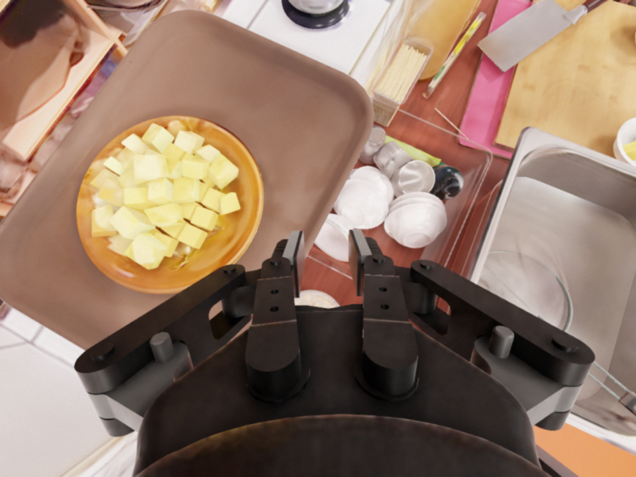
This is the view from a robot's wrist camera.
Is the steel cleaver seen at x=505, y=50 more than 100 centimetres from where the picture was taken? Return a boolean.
False
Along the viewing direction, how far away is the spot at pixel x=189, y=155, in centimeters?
About 30.0 centimetres.
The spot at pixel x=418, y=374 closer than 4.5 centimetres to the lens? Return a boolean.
False
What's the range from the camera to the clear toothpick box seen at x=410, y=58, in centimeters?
About 44.9 centimetres.
